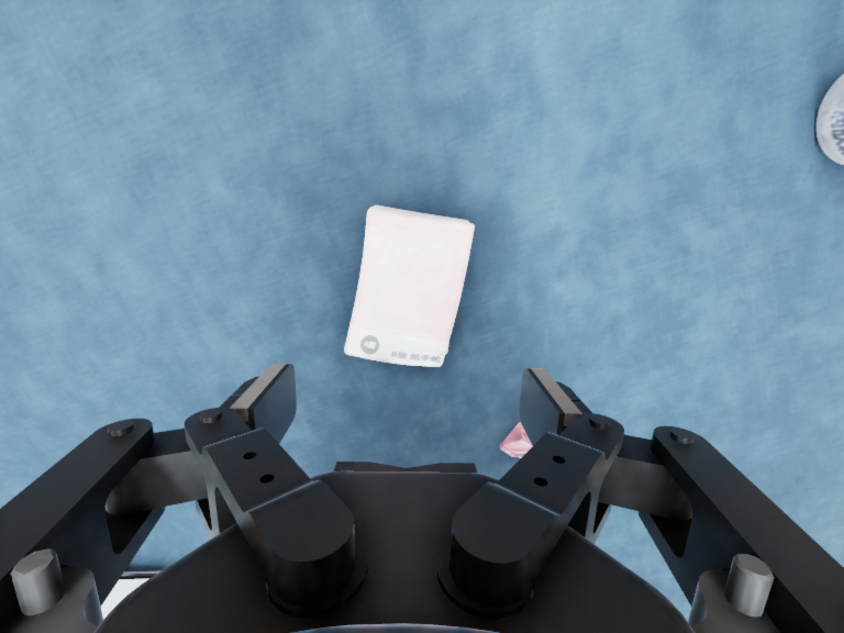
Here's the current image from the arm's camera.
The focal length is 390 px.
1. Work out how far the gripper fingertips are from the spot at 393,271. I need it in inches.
2.4 inches
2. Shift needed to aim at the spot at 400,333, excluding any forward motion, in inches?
left by 0.2 inches / up by 0.2 inches
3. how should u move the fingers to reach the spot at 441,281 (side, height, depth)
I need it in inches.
right by 0.6 inches / up by 1.3 inches / forward by 1.9 inches
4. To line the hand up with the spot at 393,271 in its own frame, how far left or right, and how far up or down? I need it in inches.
left by 0.3 inches / up by 1.4 inches
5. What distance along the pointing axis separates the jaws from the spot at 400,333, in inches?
1.9 inches
